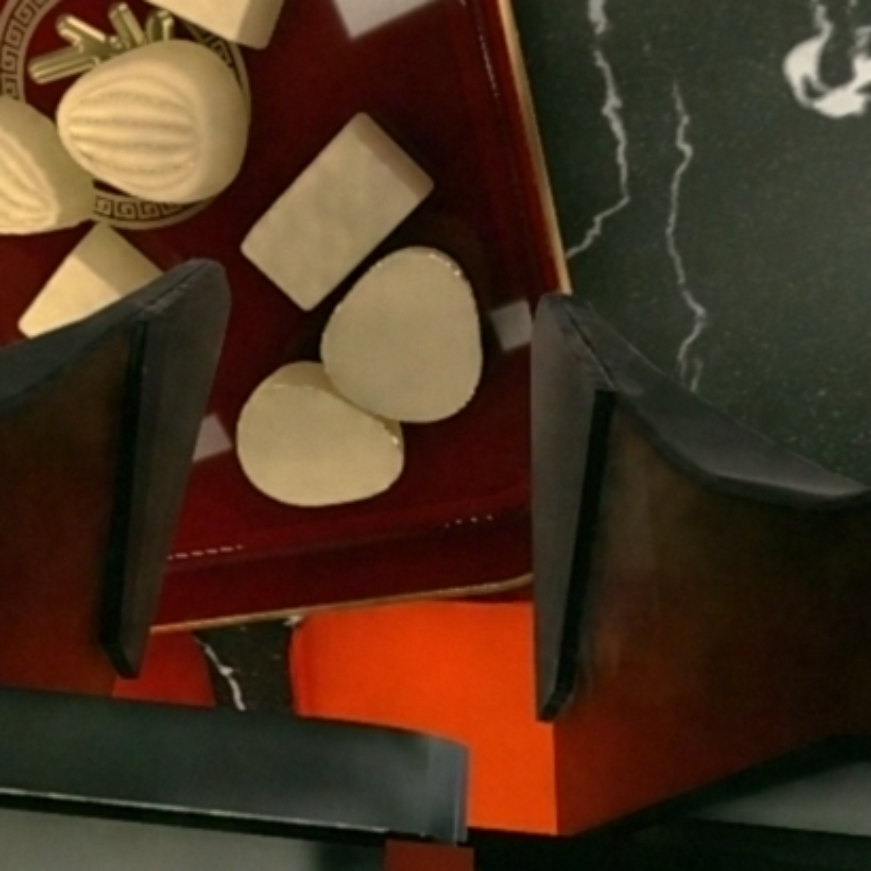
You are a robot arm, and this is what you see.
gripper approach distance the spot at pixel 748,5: 2.3 inches
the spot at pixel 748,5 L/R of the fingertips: right
